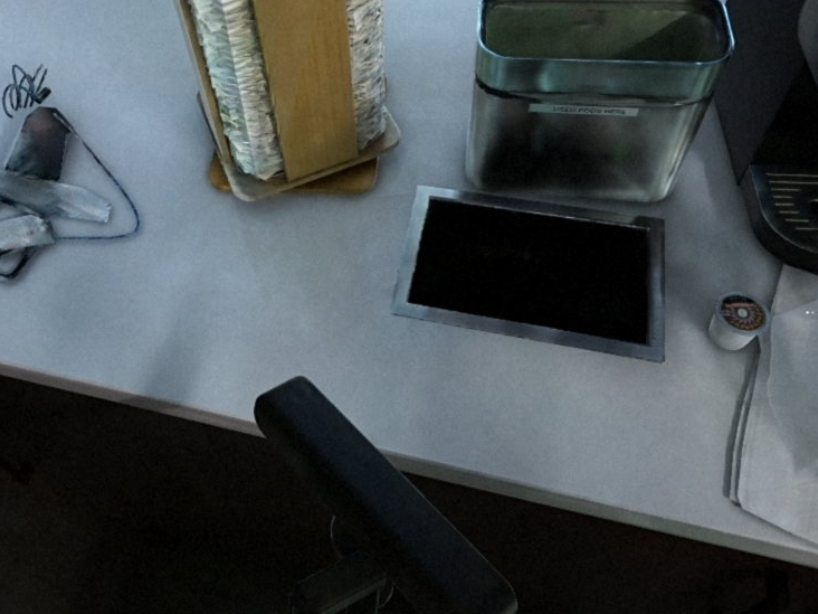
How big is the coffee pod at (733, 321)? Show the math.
True span ≈ 6.0 cm
Endpoints: (714, 342), (757, 298)
Apparent span = sqrt((757 - 714)^2 + (342 - 298)^2) = 62 px
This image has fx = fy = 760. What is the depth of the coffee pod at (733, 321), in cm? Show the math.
Distance from the camera = focal length * true span / apparent span = 760 * 6.0 / 62 = 73.5 cm
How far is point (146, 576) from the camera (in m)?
1.53
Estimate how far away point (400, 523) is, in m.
0.39
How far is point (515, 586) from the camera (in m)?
1.08
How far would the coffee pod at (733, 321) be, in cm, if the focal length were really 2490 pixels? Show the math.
Distance from the camera = focal length * true span / apparent span = 2490 * 6.0 / 62 = 241.0 cm
